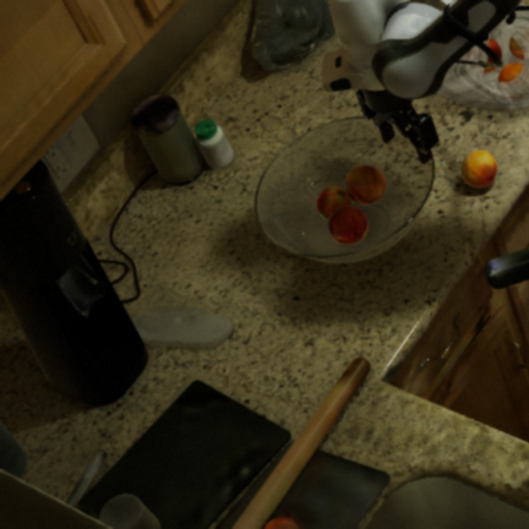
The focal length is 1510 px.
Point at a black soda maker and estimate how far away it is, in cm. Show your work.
Location: (44, 236)
Edge pixels: (13, 315), (102, 266)
Size in pixels = √((102 - 13)² + (315 - 266)²) = 102 px
Physical size ≈ 15.3 cm
Depth = focal length · physical size / size in pixels = 1510 · 15.3 / 102 = 226.5 cm
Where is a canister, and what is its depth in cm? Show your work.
Location: (153, 116)
Edge pixels: (147, 98), (189, 183)
Size in pixels = √((189 - 147)² + (183 - 98)²) = 95 px
Physical size ≈ 16.4 cm
Depth = focal length · physical size / size in pixels = 1510 · 16.4 / 95 = 260.7 cm
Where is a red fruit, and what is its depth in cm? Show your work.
Location: (341, 225)
Edge pixels: (328, 225), (368, 225)
Size in pixels = 368 - 328 = 40 px
Physical size ≈ 6.4 cm
Depth = focal length · physical size / size in pixels = 1510 · 6.4 / 40 = 241.6 cm
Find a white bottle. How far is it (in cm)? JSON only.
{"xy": [222, 151], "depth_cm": 261.2}
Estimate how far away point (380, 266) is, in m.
2.419
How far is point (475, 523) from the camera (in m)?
2.230
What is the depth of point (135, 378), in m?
2.377
